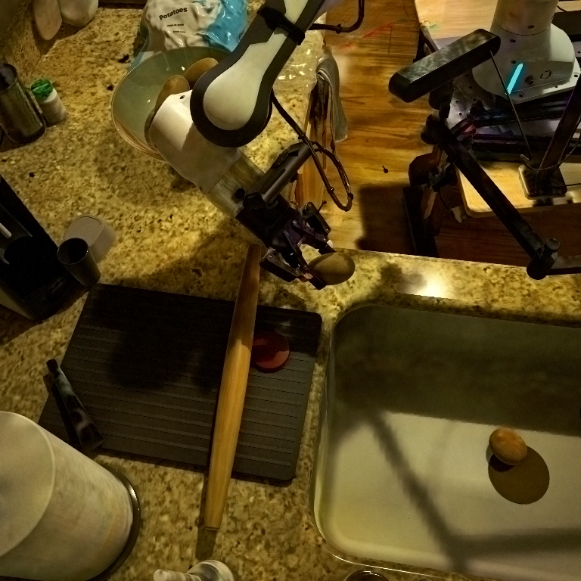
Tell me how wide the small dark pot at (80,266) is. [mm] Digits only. 52
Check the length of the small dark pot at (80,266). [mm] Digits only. 95
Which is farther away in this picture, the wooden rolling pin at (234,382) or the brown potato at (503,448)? brown potato
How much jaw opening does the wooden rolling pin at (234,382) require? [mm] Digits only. 39
